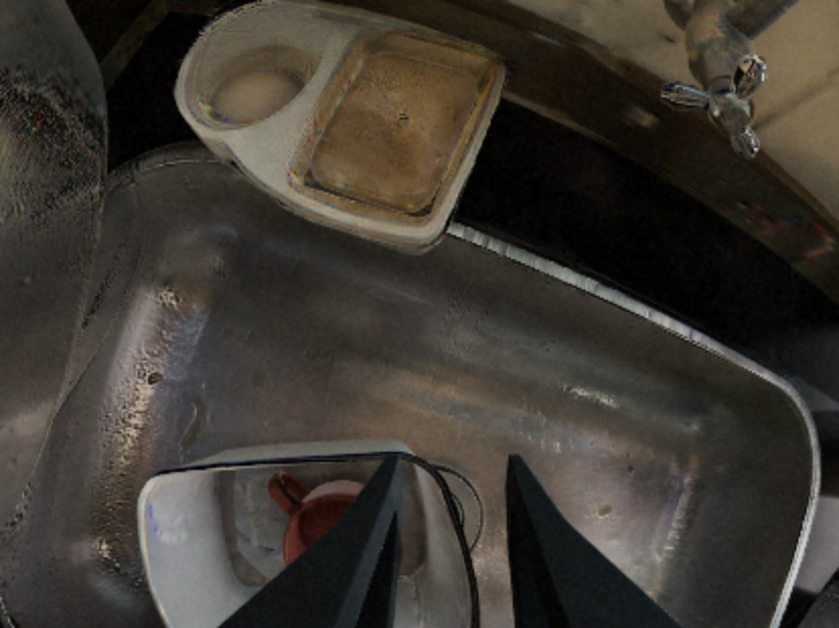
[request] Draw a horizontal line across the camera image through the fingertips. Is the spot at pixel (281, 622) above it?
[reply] No.
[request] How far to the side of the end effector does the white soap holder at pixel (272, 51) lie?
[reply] Left 4.2 in.
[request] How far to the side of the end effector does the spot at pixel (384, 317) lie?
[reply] Left 2.1 in.
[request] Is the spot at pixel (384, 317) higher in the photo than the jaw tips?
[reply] Yes.
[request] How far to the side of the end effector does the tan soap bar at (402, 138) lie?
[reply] Left 1.1 in.
